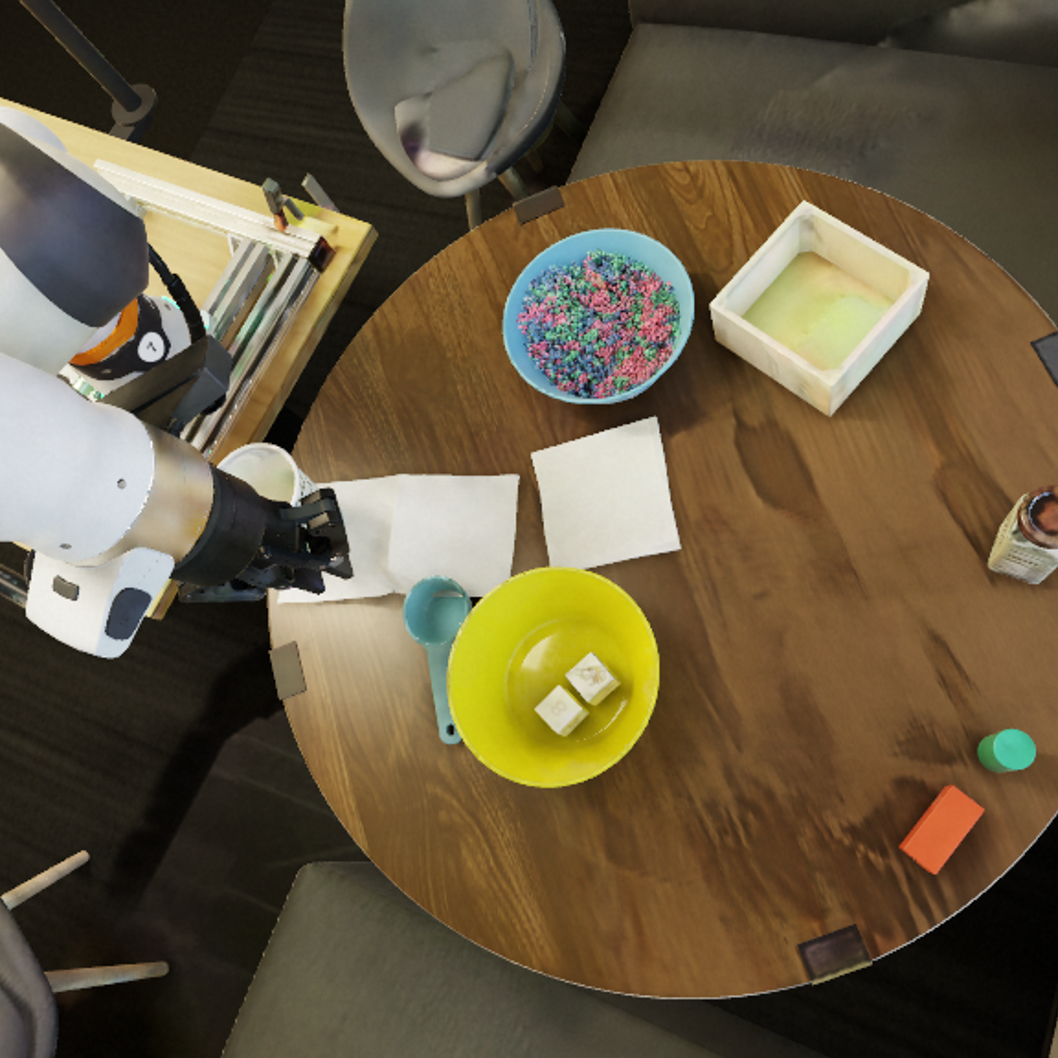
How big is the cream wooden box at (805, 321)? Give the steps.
Actual span ≈ 14.4 cm
Edges: (768, 376), (864, 235)
Span in pixels = √((864 − 768)² + (376 − 235)²) = 171 px
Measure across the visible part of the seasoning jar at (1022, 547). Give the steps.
Actual span ≈ 5.2 cm
Edges: (1001, 523), (1047, 574)
Span in pixels = √((1047 − 1001)² + (574 − 523)²) = 69 px
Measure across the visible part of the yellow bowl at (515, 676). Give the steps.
Actual span ≈ 17.5 cm
Edges: (475, 754), (631, 599)
Span in pixels = √((631 − 475)² + (754 − 599)²) = 220 px
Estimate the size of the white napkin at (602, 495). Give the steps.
Actual span ≈ 11.9 cm
Edges: (542, 507), (668, 483)
Span in pixels = √((668 − 542)² + (507 − 483)²) = 128 px
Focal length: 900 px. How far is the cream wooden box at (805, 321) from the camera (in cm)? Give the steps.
Depth = focal length × actual span ÷ span in pixels = 900 × 14.4 ÷ 171 = 75.8 cm
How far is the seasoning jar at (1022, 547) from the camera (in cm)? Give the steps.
Depth = focal length × actual span ÷ span in pixels = 900 × 5.2 ÷ 69 = 67.8 cm
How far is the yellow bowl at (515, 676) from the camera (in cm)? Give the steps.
Depth = focal length × actual span ÷ span in pixels = 900 × 17.5 ÷ 220 = 71.6 cm
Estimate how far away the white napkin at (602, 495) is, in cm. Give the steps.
Depth = focal length × actual span ÷ span in pixels = 900 × 11.9 ÷ 128 = 83.7 cm
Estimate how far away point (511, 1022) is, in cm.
133.8
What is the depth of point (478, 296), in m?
0.919
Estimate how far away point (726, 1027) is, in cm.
143.5
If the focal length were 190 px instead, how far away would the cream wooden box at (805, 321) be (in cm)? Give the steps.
Depth = focal length × actual span ÷ span in pixels = 190 × 14.4 ÷ 171 = 16.0 cm
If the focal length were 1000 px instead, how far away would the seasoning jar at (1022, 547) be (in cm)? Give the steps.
Depth = focal length × actual span ÷ span in pixels = 1000 × 5.2 ÷ 69 = 75.4 cm
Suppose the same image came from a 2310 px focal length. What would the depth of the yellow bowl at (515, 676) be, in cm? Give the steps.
Depth = focal length × actual span ÷ span in pixels = 2310 × 17.5 ÷ 220 = 183.8 cm
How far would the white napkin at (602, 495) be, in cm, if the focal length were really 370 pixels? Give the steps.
Depth = focal length × actual span ÷ span in pixels = 370 × 11.9 ÷ 128 = 34.4 cm
